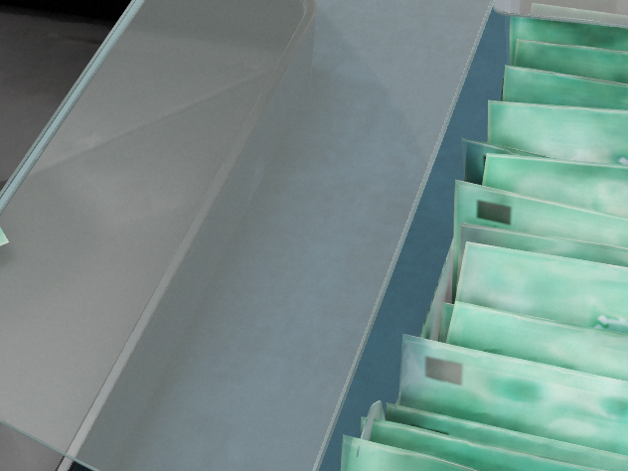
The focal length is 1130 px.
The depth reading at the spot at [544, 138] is 362 millimetres.
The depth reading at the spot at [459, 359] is 319 millimetres.
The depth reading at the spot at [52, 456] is 374 millimetres.
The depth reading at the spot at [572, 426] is 309 millimetres.
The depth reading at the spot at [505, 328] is 323 millimetres.
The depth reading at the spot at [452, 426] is 305 millimetres.
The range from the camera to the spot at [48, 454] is 375 millimetres.
